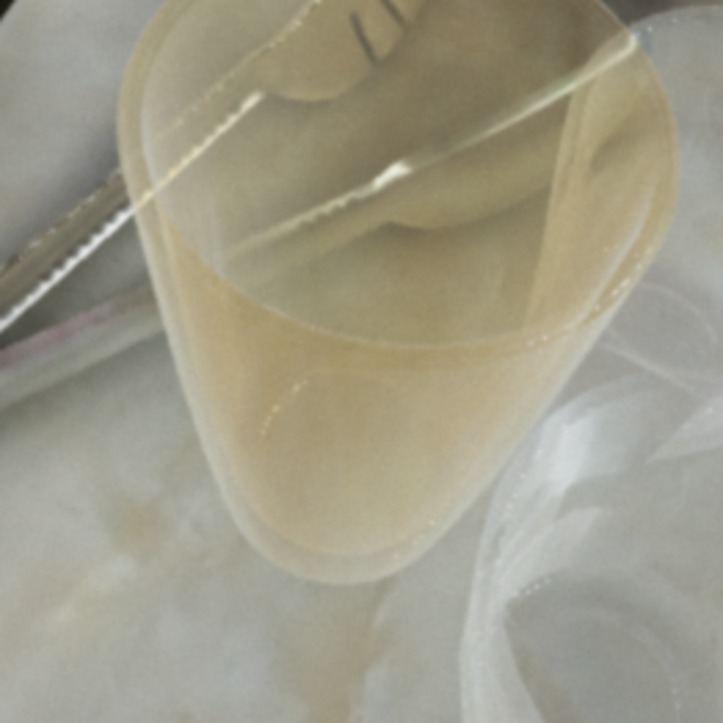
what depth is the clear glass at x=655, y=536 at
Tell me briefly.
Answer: Approximately 261 millimetres.
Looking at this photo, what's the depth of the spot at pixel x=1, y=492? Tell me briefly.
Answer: Depth: 288 millimetres.
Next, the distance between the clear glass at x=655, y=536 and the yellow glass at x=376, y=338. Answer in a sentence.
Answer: I'd say 82 millimetres.
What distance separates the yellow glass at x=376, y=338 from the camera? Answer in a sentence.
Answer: It's 292 millimetres away.
